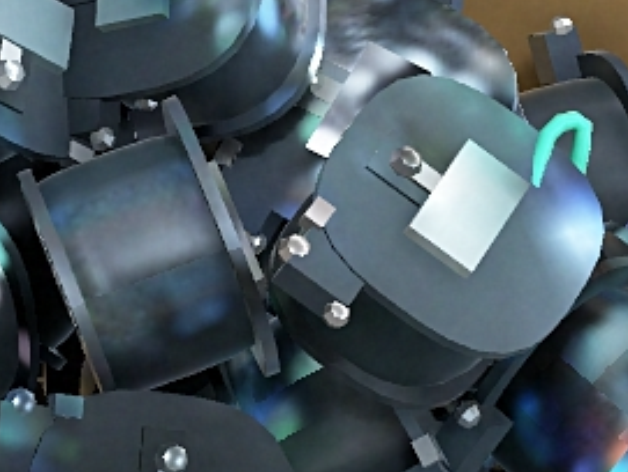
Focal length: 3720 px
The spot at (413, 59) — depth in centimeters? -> Around 48.6 centimetres
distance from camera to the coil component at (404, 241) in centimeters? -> Around 44.6 centimetres
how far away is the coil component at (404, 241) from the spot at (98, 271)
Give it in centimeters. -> Around 3.7 centimetres
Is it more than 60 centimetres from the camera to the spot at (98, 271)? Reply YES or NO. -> NO
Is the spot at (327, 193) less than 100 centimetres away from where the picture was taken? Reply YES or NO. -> YES
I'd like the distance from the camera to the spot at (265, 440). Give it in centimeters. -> Around 45.5 centimetres
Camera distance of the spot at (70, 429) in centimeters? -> Around 44.5 centimetres
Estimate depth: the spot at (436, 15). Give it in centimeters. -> Around 48.7 centimetres
